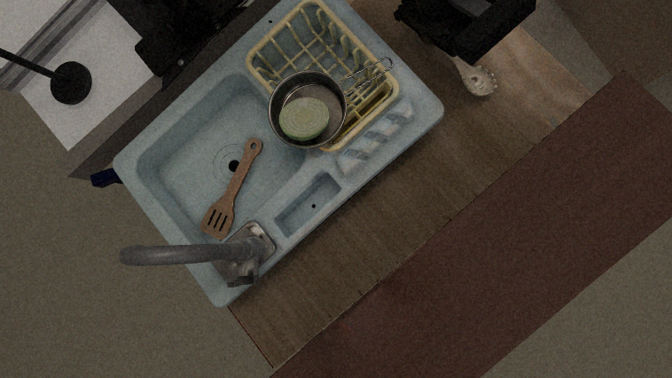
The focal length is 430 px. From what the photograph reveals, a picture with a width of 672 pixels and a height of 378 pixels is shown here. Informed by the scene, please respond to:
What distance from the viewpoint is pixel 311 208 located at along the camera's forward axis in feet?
1.944

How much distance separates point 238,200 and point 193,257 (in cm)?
23.8

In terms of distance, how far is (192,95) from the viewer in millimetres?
599

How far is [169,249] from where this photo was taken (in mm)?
390

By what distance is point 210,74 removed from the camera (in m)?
0.598

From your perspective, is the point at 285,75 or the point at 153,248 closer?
the point at 153,248

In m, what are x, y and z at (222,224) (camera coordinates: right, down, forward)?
(-0.166, 0.052, 0.631)

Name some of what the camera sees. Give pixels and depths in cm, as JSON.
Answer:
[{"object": "brown wooden slotted spatula", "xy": [212, 227], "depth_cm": 62.8}, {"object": "green toy vegetable", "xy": [296, 125], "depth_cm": 52.0}, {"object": "yellow dish rack", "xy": [300, 5], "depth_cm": 57.6}, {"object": "blue toy sink", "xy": [293, 203], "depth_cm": 56.7}, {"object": "spaghetti spoon", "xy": [476, 82], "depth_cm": 59.9}]

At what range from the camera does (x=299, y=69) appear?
63.3cm

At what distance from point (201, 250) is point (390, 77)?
31.1 centimetres

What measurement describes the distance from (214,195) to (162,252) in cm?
25.9

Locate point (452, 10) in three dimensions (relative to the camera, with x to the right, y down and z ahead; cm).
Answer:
(13.3, -20.4, 49.3)

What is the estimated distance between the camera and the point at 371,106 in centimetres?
58.8

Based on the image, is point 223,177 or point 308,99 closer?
point 308,99

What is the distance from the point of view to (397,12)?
0.534m

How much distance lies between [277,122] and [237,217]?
16.4 cm

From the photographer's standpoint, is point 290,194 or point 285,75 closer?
point 290,194

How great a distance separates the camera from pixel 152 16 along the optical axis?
58.5 centimetres
